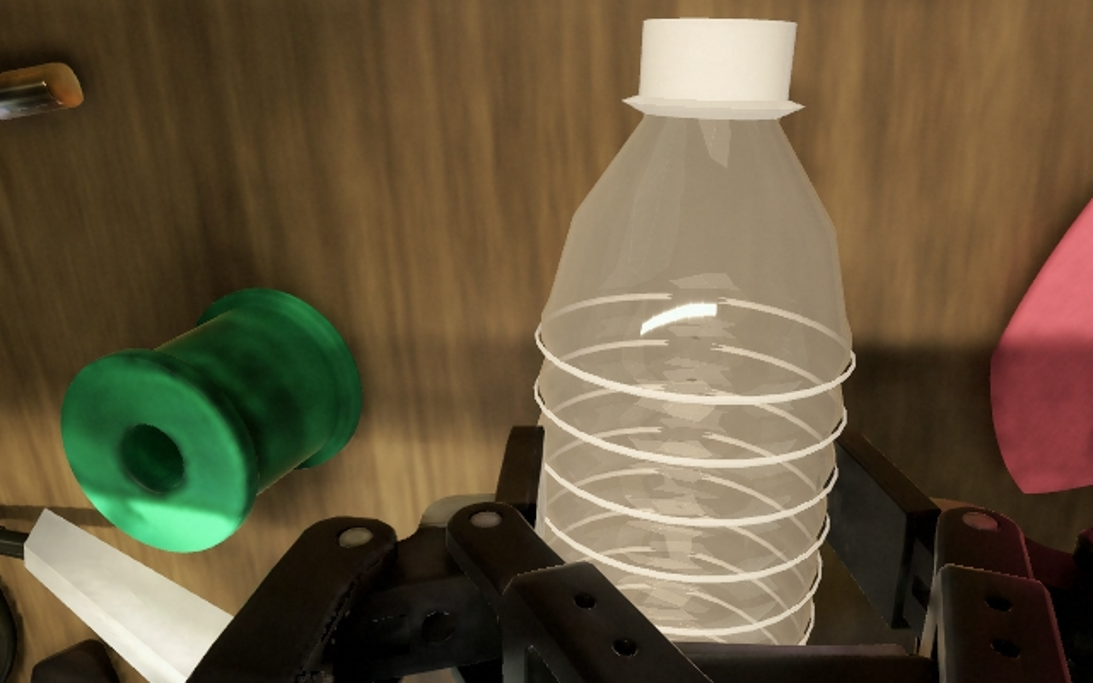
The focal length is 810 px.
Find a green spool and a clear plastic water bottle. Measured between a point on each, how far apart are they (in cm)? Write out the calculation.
Green spool: pixel (195, 468), depth ≈ 18.6 cm
Clear plastic water bottle: pixel (731, 231), depth ≈ 12.9 cm
Gap across the image ≈ 12.0 cm
Depth gap = 18.6 - 12.9 = 5.7 cm
Straight-line distance = sqrt(gap across the image^2 + depth gap^2) = sqrt(12.0^2 + 5.7^2) = 13.3 cm
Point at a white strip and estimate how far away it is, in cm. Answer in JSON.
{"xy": [146, 627], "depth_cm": 18.1}
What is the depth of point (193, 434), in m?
0.18
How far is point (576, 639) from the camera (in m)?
0.09
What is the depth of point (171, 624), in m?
0.18
